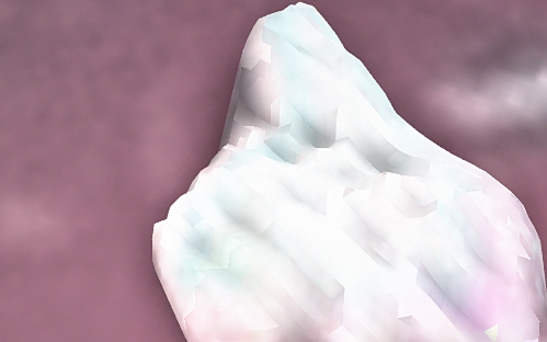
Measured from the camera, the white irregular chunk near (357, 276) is 0.21m away.
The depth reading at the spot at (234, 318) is 0.22m.
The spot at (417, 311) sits 0.21m from the camera.
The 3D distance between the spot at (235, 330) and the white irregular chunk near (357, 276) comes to 0.03m.
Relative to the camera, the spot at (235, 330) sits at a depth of 0.22m.
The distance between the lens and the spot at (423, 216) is 0.21m.
